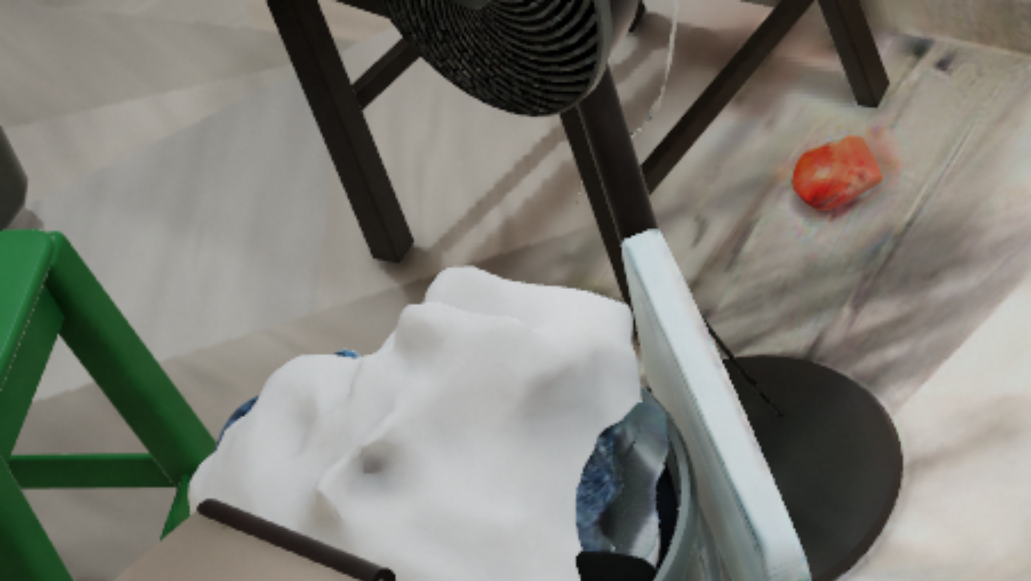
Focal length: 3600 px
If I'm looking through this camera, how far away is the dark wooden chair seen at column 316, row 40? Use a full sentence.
The image puts the dark wooden chair seen at column 316, row 40 at a depth of 3.38 m.
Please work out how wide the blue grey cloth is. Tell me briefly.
Measured across, the blue grey cloth comes to 0.05 m.
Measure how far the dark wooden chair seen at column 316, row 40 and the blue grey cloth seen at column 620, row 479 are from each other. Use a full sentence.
The Euclidean distance from the dark wooden chair seen at column 316, row 40 to the blue grey cloth seen at column 620, row 479 measures 1.02 m.
